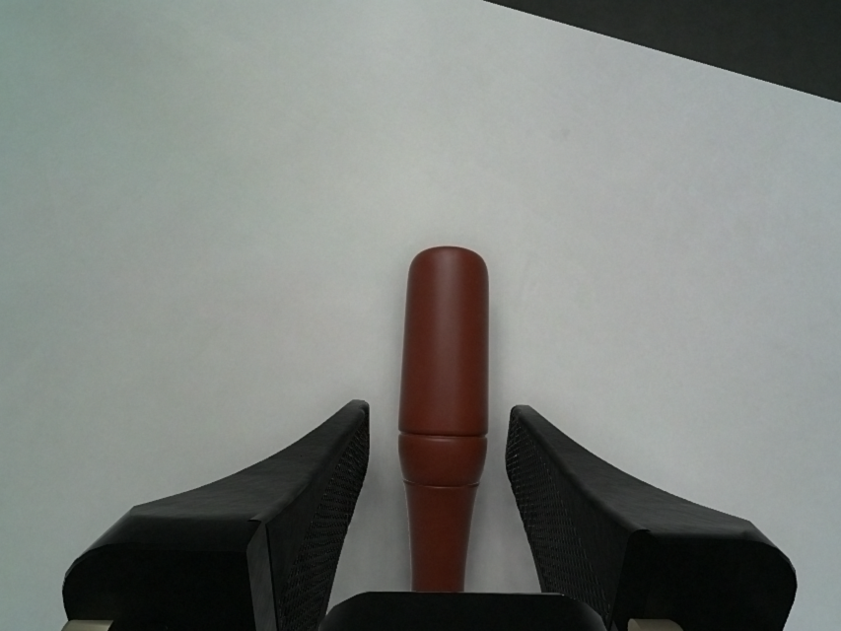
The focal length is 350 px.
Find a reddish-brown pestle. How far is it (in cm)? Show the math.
Position in the image: (451, 400)
Edge pixels: (398, 418), (488, 418)
Span in pixels = 488 - 398 = 90 px
Real span ≈ 3.0 cm
Depth = focal length · real span / span in pixels = 350 · 3.0 / 90 = 11.7 cm
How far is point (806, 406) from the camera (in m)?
0.142
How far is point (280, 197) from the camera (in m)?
0.162
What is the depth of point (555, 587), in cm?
7.5
